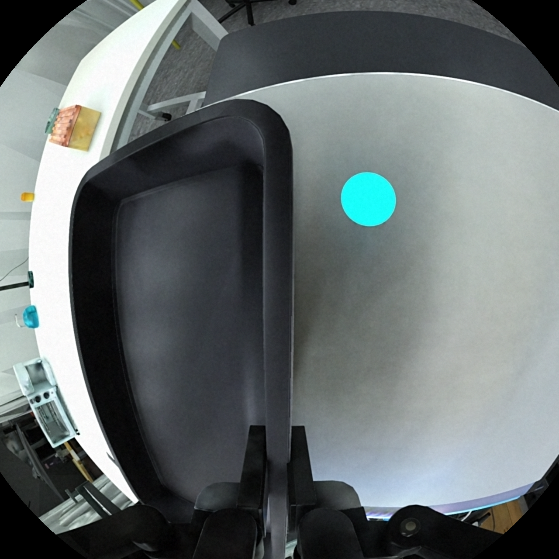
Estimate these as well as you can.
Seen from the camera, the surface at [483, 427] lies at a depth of 7.5 centimeters.
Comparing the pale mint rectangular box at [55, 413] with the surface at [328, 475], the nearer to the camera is the surface at [328, 475].
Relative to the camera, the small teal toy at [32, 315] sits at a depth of 64.8 centimeters.
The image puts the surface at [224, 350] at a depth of 8.7 centimeters.
